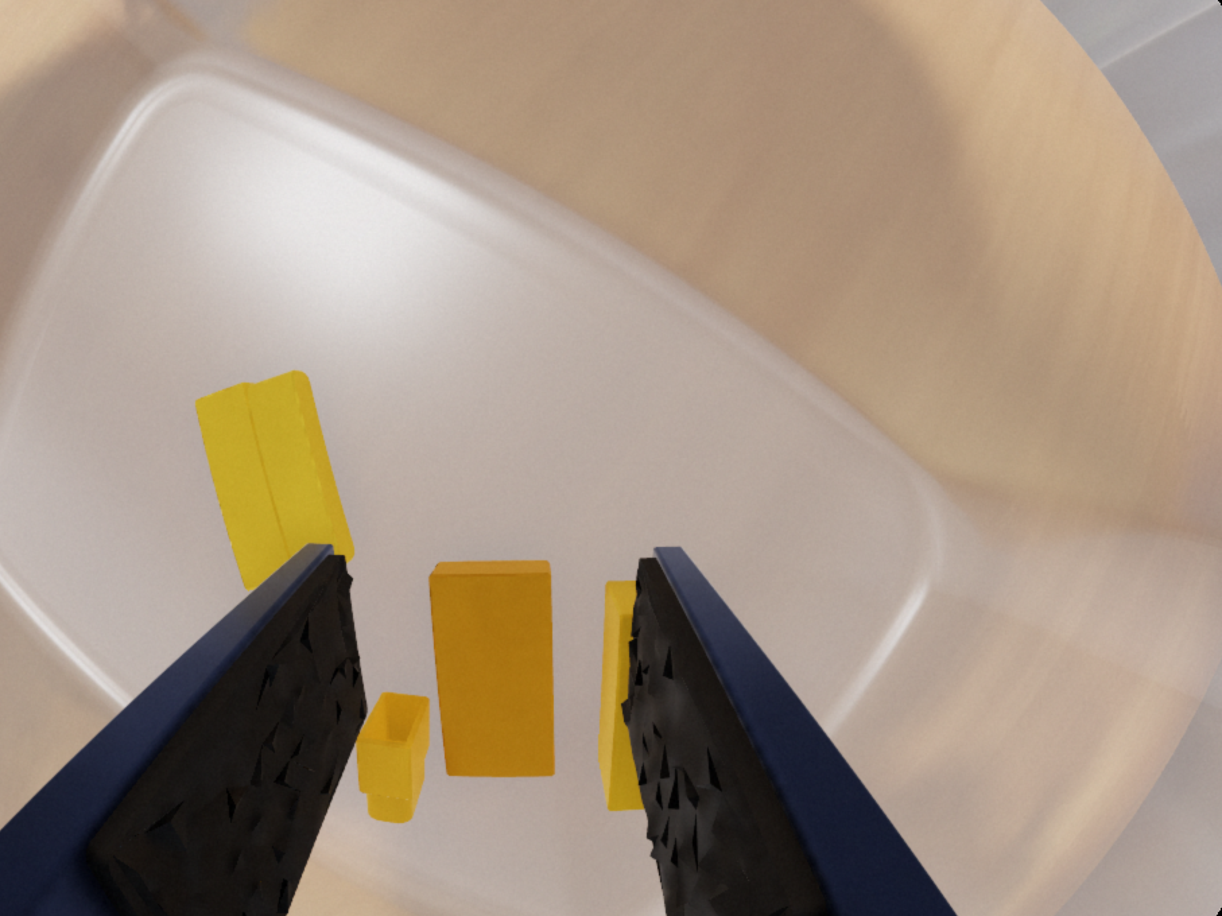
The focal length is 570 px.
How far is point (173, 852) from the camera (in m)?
0.025
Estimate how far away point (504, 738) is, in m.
0.093
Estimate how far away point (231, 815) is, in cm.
3.4
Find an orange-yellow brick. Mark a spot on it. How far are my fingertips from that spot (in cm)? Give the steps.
Where the fingertips would meet: at (492, 643), depth ≈ 7.1 cm
Orange-yellow brick: at (487, 618), depth ≈ 9.1 cm
Ahead = object depth - fingertip depth = 9.1 - 7.1 = 2.0 cm
Right of the fingertips ≈ -0.2 cm
Down from the fingertips ≈ 0.2 cm
Distance = √(ahead² + right² + down²) = √(2.0² + (-0.2)² + 0.2²) = 2.0 cm
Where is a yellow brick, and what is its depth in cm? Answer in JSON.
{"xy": [282, 426], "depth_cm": 9.3}
